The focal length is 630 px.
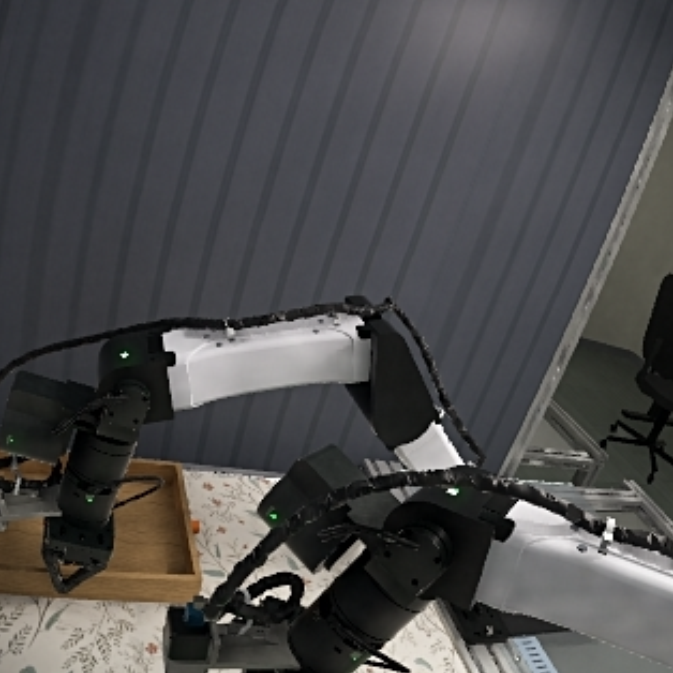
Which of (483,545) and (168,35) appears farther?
(168,35)

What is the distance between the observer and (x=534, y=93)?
2.847 feet

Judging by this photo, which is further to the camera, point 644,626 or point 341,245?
point 341,245

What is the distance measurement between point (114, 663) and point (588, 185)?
3.105 ft

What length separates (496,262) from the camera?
38.39 inches

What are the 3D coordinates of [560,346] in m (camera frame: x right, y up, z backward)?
(0.398, -0.013, -1.080)

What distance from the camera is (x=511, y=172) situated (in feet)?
3.002

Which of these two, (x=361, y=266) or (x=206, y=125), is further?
(x=361, y=266)

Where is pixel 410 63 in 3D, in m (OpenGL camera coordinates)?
(0.095, 0.375, -0.809)

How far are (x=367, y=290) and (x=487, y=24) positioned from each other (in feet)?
1.409

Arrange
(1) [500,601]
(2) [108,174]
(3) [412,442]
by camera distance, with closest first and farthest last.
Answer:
(1) [500,601]
(3) [412,442]
(2) [108,174]

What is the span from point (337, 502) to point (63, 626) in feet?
1.487

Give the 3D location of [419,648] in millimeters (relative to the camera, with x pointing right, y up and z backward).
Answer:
(97, -376, -696)

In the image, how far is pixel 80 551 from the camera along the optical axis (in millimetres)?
533

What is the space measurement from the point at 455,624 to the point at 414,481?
20.93 inches

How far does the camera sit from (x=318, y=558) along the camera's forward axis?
39.0 centimetres

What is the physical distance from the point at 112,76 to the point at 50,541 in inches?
21.59

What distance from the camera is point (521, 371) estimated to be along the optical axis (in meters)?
1.082

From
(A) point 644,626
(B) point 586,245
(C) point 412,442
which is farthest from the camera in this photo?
(B) point 586,245

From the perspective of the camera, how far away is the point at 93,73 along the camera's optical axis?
2.337 feet

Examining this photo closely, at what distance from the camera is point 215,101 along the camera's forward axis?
0.770 metres

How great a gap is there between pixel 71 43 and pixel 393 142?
0.448m

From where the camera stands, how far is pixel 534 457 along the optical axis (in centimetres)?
135.5
